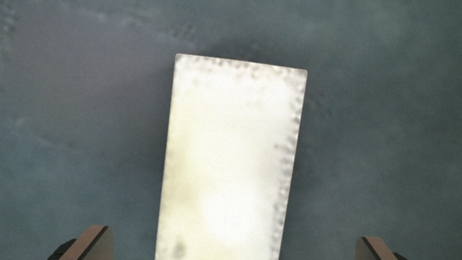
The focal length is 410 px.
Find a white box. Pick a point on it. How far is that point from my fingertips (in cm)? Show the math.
Where the fingertips would meet: pixel (233, 248), depth ≈ 14.9 cm
White box: pixel (240, 126), depth ≈ 18.5 cm
Ahead = object depth - fingertip depth = 18.5 - 14.9 = 3.6 cm
Right of the fingertips ≈ 0.4 cm
Down from the fingertips ≈ -4.5 cm
Distance = √(ahead² + right² + down²) = √(3.6² + 0.4² + (-4.5)²) = 5.8 cm
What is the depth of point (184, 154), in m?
0.188
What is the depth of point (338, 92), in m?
0.233
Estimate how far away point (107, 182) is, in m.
0.246
